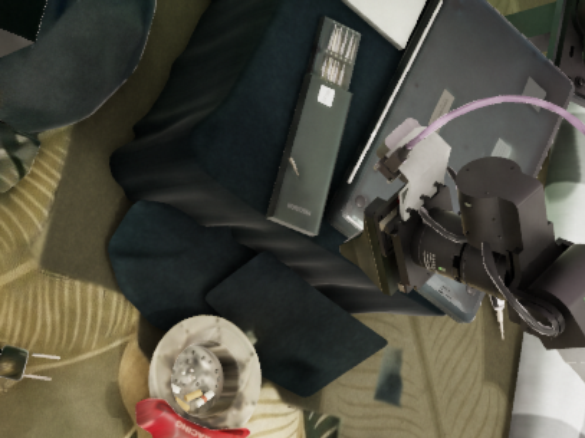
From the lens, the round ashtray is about 1.67 m away.
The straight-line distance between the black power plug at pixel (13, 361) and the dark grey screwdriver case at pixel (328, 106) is 0.42 m.
